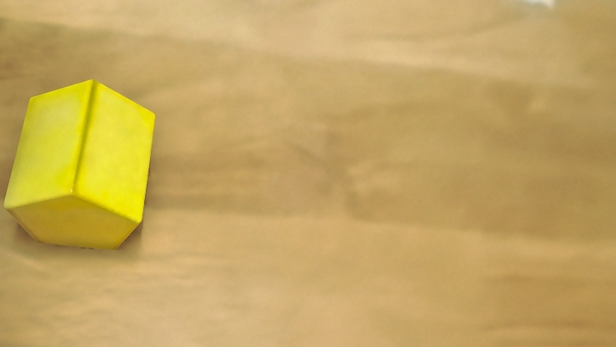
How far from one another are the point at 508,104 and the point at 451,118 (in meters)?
0.030

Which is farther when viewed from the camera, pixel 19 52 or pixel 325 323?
pixel 19 52

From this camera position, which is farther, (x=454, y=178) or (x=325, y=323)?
(x=454, y=178)

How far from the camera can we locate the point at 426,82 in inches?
11.74

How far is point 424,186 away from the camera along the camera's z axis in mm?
270

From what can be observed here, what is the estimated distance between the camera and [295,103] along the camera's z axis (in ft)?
0.901

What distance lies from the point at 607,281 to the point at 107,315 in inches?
7.29

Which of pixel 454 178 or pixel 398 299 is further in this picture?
pixel 454 178

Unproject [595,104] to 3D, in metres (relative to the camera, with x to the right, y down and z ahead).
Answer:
(0.128, -0.031, 0.317)

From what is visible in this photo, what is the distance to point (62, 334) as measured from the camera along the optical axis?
0.206m

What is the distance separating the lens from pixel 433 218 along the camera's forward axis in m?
0.263

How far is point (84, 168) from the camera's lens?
0.641ft

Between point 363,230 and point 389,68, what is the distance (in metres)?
0.080

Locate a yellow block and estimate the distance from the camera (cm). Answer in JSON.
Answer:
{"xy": [96, 143], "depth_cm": 20.2}

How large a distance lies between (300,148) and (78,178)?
0.313 ft

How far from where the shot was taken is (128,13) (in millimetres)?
276

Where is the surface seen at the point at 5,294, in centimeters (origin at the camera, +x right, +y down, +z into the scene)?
(-9.4, 3.7, 20.8)

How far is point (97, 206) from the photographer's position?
0.643 ft
